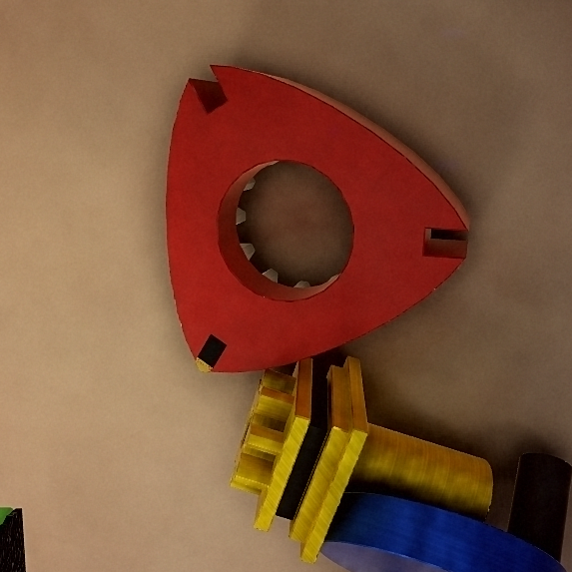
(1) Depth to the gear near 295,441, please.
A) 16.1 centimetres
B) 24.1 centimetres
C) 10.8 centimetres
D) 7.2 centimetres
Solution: A
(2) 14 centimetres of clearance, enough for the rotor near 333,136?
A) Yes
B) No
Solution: A
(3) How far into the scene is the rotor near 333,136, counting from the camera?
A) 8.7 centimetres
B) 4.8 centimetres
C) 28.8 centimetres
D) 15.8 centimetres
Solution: D
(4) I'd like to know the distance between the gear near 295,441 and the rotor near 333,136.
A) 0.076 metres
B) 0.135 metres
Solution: A
